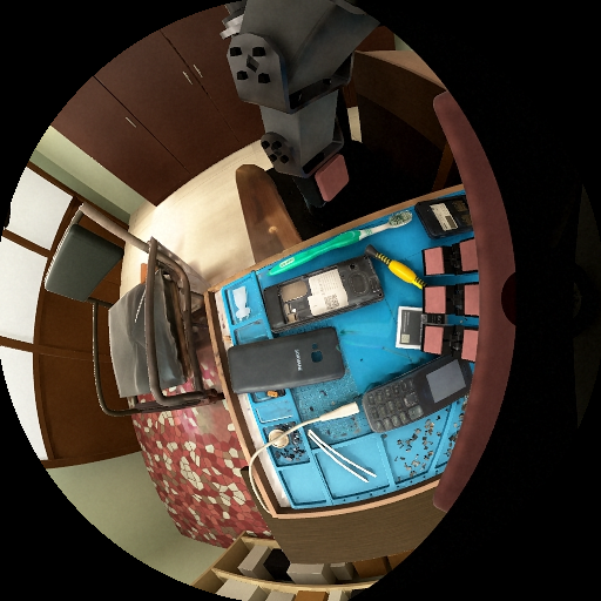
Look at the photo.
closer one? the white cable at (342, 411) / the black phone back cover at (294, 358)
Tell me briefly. The white cable, I think.
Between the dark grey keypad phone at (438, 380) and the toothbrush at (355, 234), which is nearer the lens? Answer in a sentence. The dark grey keypad phone is the nearer one.
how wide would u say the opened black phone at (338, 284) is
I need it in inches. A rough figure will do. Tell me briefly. About 2 inches across.
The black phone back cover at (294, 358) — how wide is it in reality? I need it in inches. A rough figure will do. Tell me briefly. About 2 inches across.
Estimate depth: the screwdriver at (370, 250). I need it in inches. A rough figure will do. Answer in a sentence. It's roughly 8 inches from the lens.
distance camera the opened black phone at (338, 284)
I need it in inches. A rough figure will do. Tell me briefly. Approximately 8 inches.
